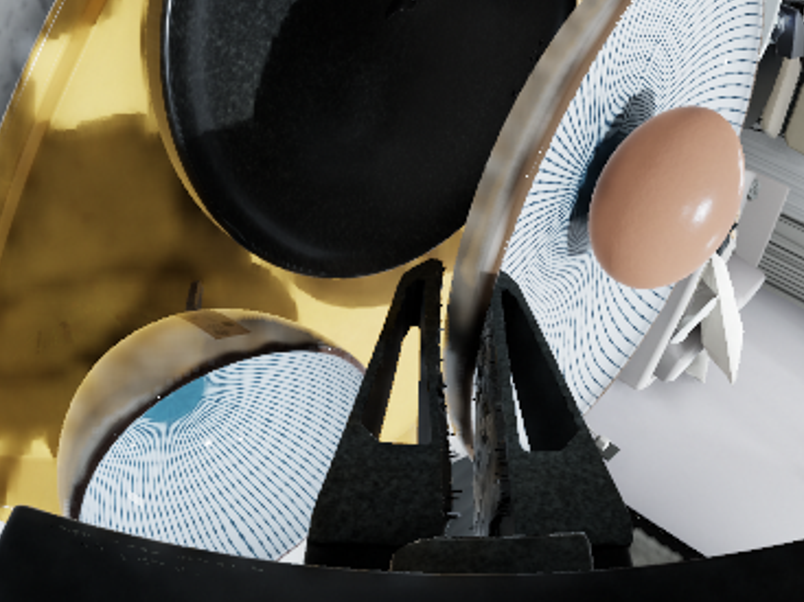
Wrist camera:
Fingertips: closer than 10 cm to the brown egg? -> Yes.
